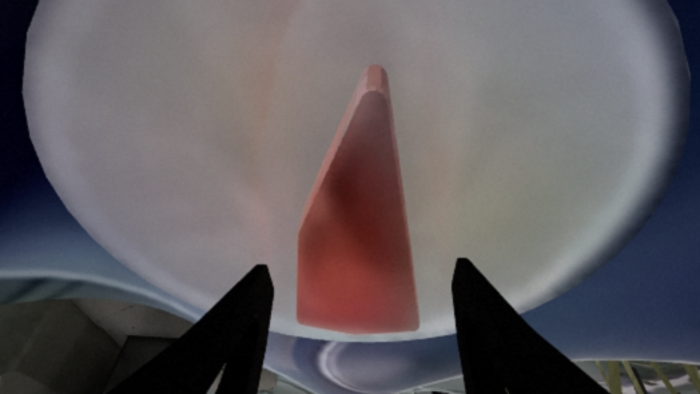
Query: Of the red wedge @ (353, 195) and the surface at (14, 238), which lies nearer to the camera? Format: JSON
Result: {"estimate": "red wedge @ (353, 195)"}
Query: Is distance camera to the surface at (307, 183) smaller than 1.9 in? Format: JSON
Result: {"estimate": false}
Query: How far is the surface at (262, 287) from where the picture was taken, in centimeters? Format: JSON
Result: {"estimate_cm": 10.4}
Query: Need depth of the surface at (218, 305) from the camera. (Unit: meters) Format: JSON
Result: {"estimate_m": 0.087}
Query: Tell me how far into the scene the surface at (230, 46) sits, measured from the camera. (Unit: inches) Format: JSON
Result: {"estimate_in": 2.9}
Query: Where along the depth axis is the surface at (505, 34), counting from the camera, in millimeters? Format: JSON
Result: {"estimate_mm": 67}
